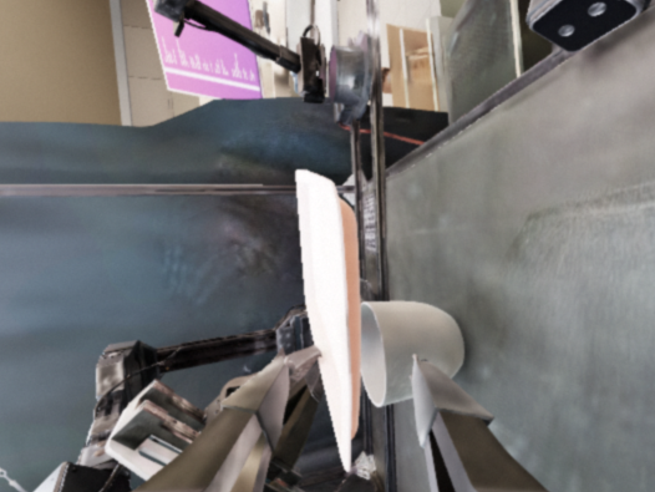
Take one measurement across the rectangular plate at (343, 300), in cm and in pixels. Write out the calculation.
Actual size ≈ 14.0 cm
Opposite edges: (324, 177), (346, 472)
Size in pixels = √((346 − 324)² + (472 − 177)²) = 296 px
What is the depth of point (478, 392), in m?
0.333
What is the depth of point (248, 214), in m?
0.730
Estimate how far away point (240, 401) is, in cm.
8.8
